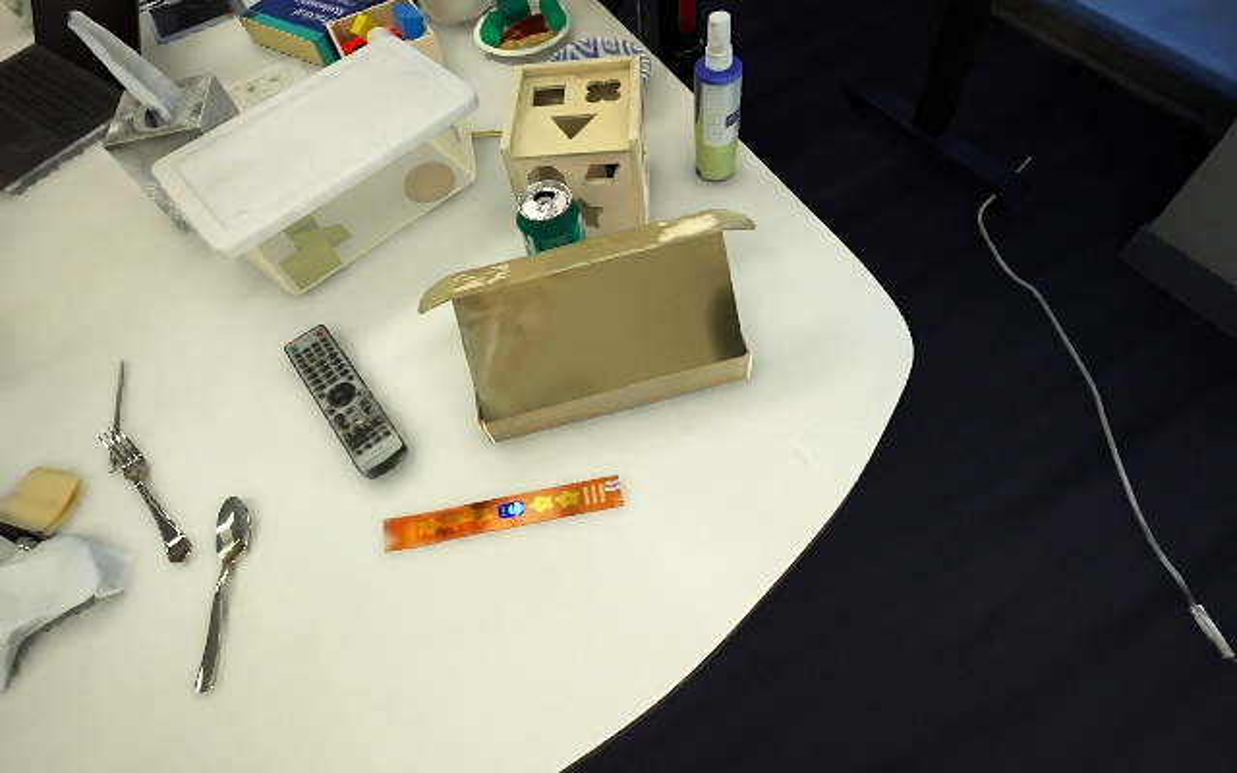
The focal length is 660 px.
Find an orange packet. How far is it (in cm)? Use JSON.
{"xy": [513, 515], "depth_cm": 59.9}
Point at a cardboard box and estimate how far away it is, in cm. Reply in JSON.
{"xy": [578, 339], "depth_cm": 59.6}
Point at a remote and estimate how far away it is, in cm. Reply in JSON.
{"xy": [339, 381], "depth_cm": 67.9}
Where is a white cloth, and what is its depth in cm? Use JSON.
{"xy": [43, 584], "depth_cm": 58.0}
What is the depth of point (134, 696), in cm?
55.5
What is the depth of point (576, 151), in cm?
66.2
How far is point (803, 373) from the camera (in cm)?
65.1
